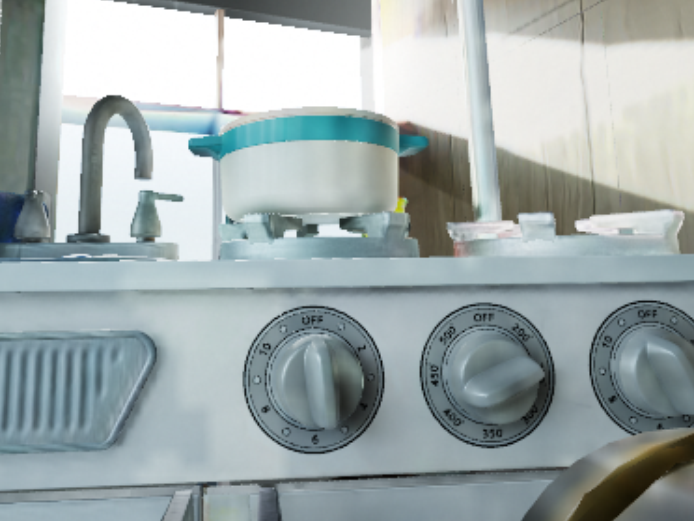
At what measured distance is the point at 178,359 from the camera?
0.189m

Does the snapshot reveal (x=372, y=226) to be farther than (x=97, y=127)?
No

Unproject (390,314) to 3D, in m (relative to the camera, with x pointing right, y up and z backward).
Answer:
(0.014, -0.020, -0.211)

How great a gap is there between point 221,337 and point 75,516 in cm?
8.7

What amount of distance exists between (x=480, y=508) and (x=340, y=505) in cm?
5.8

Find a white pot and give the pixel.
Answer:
[334, 157]

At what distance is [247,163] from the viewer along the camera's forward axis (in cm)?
26.9

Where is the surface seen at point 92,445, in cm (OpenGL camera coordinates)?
(-10.3, -7.1, -18.0)

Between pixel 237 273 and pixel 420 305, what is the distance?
0.263ft

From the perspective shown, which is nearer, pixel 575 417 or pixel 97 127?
pixel 575 417

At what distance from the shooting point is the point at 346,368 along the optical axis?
0.200 m

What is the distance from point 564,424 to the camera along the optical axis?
0.230 metres

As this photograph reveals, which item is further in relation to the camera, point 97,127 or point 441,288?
point 97,127

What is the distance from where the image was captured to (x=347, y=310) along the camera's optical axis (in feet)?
0.679

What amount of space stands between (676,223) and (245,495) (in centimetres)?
28.5

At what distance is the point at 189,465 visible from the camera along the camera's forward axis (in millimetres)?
191

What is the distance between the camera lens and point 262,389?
0.198 metres

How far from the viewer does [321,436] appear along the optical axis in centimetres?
20.4
